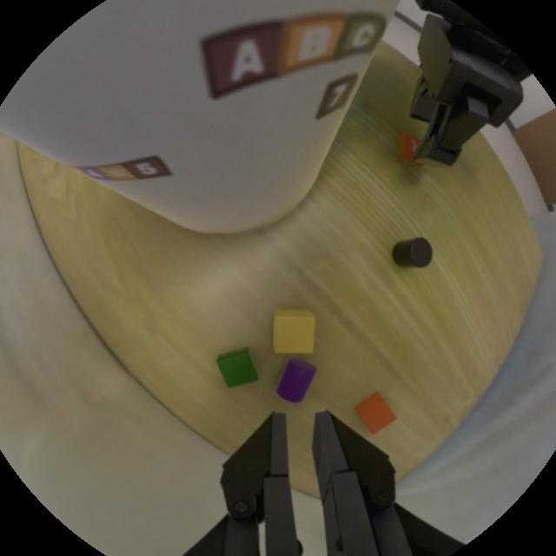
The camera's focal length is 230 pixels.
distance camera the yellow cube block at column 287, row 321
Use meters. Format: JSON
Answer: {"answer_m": 0.171}
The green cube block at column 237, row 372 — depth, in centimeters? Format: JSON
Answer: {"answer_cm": 18.6}
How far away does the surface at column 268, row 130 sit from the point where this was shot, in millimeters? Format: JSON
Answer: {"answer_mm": 61}
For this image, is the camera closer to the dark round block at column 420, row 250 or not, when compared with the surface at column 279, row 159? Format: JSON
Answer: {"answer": false}
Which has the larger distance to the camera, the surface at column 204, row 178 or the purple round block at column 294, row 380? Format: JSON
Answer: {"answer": "purple round block at column 294, row 380"}
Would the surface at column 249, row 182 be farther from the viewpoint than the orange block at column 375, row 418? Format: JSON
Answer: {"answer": false}
